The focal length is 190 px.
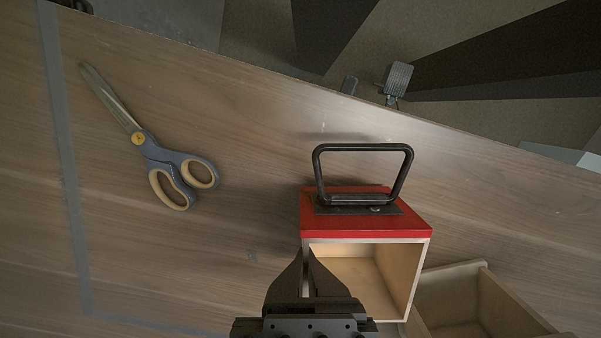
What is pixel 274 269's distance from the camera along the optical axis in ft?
1.008

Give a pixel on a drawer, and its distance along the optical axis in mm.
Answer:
[347,219], 177 mm

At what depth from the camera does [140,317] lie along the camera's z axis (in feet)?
1.141

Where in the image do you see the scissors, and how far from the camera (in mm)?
[147,142], 227 mm

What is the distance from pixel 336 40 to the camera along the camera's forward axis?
0.469 metres

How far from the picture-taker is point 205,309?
339mm

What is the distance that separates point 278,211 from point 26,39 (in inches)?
13.52

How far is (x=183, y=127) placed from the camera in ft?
0.766

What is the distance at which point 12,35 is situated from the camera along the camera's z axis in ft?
0.668

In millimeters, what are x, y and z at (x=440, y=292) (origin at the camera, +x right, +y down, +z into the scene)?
(230, 203, 307)

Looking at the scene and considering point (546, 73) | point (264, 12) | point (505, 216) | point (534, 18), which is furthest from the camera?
point (264, 12)

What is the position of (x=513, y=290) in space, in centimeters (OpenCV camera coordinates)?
(36.1, 20.5, 31.6)

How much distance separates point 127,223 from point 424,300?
490 millimetres

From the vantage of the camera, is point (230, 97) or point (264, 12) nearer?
point (230, 97)

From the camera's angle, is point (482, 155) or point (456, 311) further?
point (456, 311)

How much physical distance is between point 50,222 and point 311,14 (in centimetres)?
56.5

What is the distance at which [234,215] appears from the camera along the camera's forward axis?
0.274 metres

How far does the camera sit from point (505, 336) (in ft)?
0.894

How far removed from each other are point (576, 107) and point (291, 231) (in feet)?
5.816
